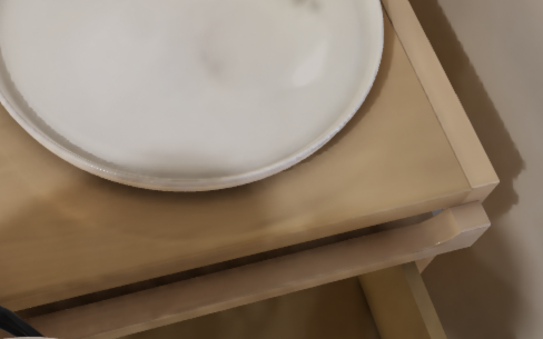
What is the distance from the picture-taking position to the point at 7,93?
1.359 feet

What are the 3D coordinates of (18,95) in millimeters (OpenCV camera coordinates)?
(-154, -45, 422)

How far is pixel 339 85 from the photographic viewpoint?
1.485 ft

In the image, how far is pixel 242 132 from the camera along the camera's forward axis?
428mm

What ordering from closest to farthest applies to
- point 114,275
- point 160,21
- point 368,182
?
point 114,275
point 368,182
point 160,21

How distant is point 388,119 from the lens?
0.454 meters

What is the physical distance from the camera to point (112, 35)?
45.2 centimetres

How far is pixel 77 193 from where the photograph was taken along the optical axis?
1.326ft

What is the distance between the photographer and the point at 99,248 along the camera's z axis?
390mm

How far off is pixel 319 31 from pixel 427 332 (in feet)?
0.717

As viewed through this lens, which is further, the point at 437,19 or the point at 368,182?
the point at 437,19

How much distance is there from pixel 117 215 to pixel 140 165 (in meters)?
0.032

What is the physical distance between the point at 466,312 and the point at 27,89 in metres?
0.526

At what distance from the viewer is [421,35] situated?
48.9cm

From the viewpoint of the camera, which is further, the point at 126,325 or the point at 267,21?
the point at 267,21

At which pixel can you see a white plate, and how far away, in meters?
(239, 45), 0.460 meters

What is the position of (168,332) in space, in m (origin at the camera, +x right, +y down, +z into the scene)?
(-0.082, 0.130, 0.559)

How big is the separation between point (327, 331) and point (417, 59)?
0.771 ft
